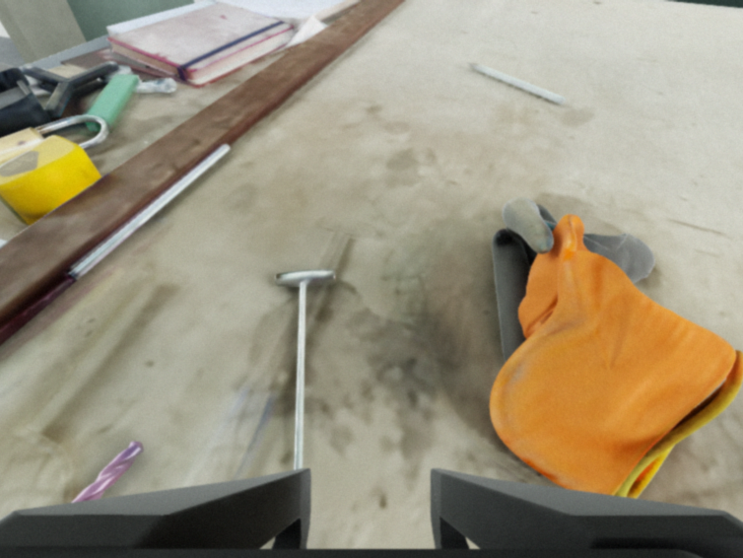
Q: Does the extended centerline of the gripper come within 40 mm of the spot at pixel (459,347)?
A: nope
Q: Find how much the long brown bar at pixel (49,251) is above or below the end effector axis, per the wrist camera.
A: up by 81 mm
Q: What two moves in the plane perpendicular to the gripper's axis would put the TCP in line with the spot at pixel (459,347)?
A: right by 51 mm; up by 24 mm
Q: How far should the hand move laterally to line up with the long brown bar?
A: left by 208 mm
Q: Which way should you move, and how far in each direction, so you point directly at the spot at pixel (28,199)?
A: left by 244 mm; up by 121 mm
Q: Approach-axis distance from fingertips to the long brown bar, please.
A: 140 mm
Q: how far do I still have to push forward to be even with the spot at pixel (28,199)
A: 164 mm
